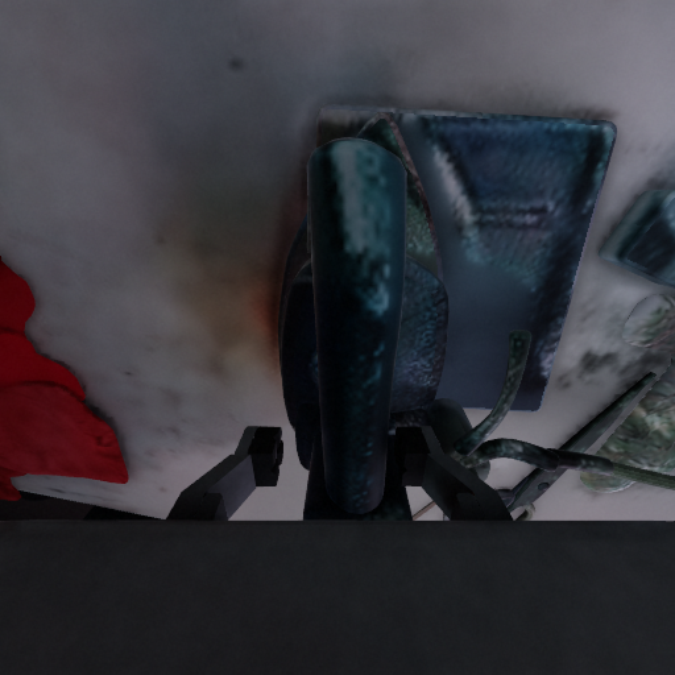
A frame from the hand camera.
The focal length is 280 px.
The depth of pixel column 170, row 285 exceeds that of pixel column 298, row 45 by 5.9cm.
Measured in 3D, the distance from pixel column 617, row 65 to the thin green cord at column 666, row 479 is 22.8cm.
Seen from the camera, pixel column 421, row 336 lies at a depth of 15.7cm.
The depth of the thin green cord at column 666, row 479 is 14.2cm.
From the viewpoint of this photo, pixel column 617, row 65 is 15.8cm away.
The distance between the lens and pixel column 447, row 469 is 9.7cm.
In this image, the depth of pixel column 53, row 288 is roughly 21.7cm.
